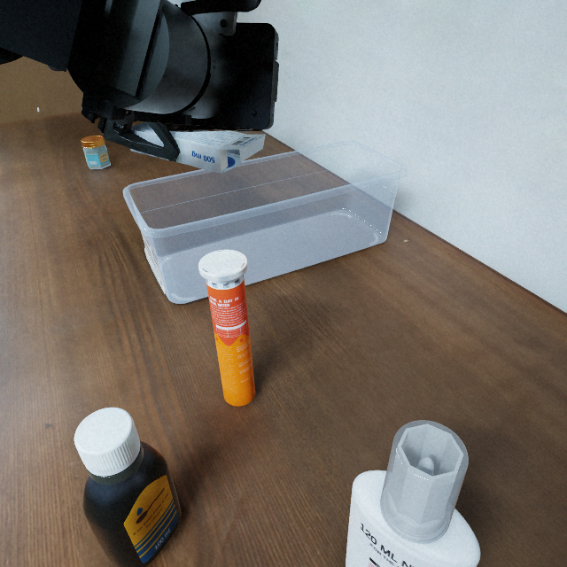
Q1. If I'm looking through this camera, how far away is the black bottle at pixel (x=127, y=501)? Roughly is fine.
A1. 0.25 m

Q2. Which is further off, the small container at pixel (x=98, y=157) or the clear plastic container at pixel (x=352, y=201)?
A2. the small container

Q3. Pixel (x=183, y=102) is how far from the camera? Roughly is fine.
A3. 0.25 m

